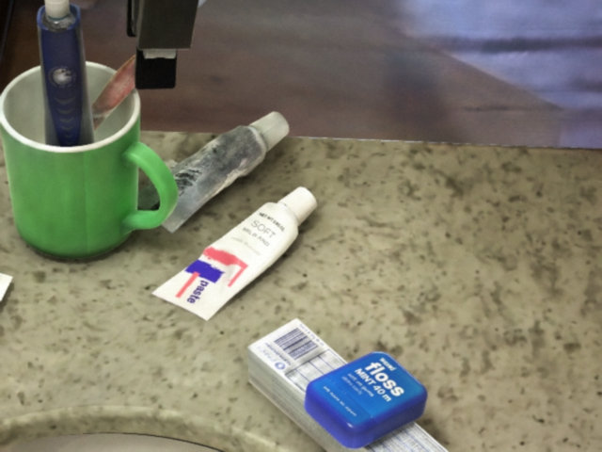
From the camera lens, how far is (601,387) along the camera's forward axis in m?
1.129

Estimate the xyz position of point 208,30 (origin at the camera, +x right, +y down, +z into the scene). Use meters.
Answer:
(-0.118, -0.248, 2.731)

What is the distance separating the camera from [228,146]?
4.047ft

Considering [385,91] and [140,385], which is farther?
[385,91]

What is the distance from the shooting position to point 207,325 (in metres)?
1.156

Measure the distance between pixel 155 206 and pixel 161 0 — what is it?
201 millimetres

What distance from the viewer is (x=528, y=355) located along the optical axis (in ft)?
3.757

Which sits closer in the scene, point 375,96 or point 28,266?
point 28,266

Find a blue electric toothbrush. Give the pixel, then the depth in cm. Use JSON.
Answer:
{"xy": [70, 92], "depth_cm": 111.7}

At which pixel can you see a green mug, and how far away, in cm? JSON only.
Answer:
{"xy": [86, 182], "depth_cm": 114.5}

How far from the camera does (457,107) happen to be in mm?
2631

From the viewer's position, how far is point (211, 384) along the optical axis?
1.124 meters

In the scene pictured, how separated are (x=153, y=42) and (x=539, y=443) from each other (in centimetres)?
28.3

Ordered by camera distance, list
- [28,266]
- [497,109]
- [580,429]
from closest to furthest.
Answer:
[580,429], [28,266], [497,109]

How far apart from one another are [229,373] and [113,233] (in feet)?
0.365

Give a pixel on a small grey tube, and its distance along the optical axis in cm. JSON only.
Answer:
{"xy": [228, 152], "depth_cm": 123.1}

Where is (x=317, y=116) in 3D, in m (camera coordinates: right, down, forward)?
(0.020, -0.133, 2.612)

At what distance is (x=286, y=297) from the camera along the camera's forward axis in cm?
117.3

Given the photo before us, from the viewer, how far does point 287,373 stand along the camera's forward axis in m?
1.092

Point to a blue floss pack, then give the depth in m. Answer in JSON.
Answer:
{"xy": [355, 408], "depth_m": 1.050}

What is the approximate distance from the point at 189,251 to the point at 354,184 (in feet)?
0.361

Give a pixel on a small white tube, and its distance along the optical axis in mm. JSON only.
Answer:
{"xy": [188, 290], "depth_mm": 1170}
